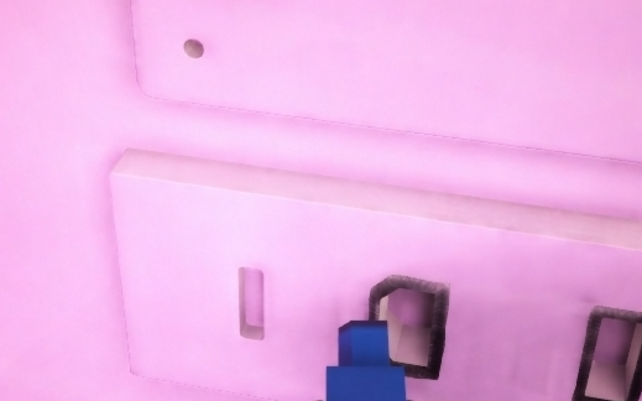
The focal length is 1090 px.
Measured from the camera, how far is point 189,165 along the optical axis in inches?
7.64

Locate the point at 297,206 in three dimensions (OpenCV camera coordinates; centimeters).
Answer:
(-0.4, 0.1, 18.6)

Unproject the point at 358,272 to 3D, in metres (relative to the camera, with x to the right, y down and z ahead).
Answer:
(0.007, 0.013, 0.192)

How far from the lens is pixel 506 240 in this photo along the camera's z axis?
0.593 feet

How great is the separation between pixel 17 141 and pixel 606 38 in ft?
0.356

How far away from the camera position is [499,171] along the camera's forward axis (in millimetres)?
184

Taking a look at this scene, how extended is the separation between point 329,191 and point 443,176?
20mm

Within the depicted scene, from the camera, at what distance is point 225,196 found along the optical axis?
18.9cm

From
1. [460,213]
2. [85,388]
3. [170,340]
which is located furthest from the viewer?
[85,388]

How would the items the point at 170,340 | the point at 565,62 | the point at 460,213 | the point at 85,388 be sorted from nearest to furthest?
the point at 565,62 < the point at 460,213 < the point at 170,340 < the point at 85,388

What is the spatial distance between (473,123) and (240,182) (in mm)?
44

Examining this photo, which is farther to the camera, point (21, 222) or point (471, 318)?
point (21, 222)

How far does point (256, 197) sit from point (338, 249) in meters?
0.017

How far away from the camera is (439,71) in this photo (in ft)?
0.545

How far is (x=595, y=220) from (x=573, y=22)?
0.040 meters

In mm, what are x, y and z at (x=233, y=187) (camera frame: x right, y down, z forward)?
(-15, -2, 188)

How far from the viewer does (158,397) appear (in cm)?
23.4

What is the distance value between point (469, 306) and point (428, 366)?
17 millimetres

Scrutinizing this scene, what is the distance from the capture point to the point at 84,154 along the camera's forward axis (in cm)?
20.1

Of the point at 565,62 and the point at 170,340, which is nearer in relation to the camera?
the point at 565,62

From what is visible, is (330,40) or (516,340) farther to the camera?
(516,340)

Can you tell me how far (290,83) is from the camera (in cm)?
17.3

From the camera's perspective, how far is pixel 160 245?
198mm
